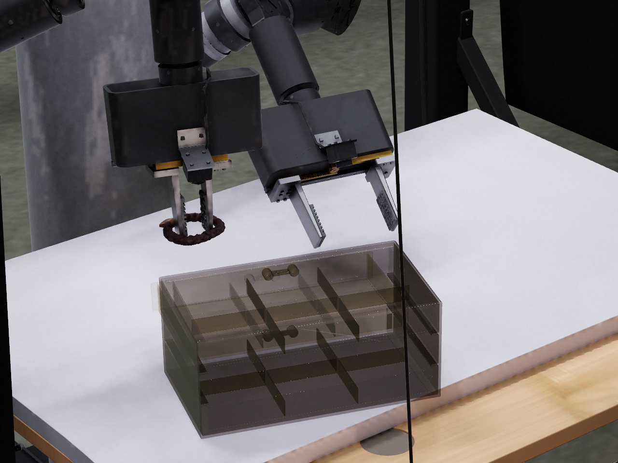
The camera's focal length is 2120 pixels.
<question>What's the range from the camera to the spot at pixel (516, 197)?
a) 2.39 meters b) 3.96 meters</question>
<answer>a</answer>
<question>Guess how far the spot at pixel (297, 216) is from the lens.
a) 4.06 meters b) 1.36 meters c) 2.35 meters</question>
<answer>c</answer>
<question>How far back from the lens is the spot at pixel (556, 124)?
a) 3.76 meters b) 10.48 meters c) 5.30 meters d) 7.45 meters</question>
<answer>a</answer>
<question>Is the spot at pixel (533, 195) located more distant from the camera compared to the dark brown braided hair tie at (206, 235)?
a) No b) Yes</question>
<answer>b</answer>
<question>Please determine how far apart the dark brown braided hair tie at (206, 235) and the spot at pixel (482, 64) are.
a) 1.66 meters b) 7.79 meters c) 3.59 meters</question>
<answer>a</answer>
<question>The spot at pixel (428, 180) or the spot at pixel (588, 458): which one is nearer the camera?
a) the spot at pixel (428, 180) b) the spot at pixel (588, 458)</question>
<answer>a</answer>
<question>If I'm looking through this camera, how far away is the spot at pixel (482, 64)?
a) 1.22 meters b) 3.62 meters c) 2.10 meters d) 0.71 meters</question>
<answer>b</answer>
